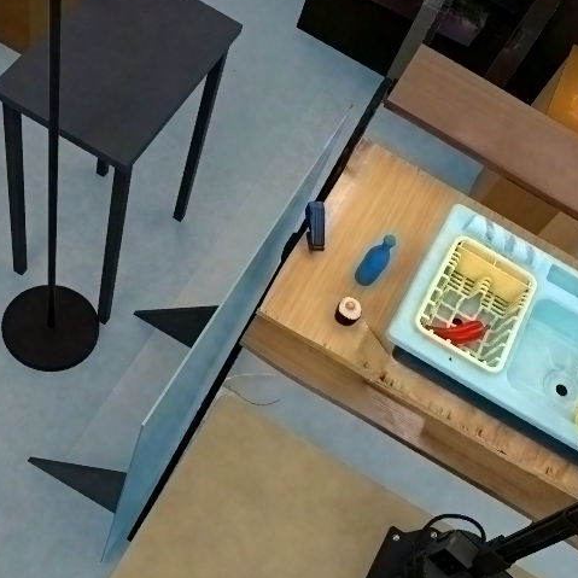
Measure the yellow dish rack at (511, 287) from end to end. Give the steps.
Physical size ≈ 13.4 cm
Edge pixels: (432, 280), (519, 326)
Size in pixels = √((519 - 432)² + (326 - 280)²) = 98 px
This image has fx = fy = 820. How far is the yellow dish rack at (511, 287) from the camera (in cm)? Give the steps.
Depth = focal length × physical size / size in pixels = 820 × 13.4 / 98 = 112.1 cm
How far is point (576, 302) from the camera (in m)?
1.159
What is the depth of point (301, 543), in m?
1.035
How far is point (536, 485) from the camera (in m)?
1.128
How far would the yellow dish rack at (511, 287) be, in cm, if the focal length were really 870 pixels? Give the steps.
Depth = focal length × physical size / size in pixels = 870 × 13.4 / 98 = 119.0 cm
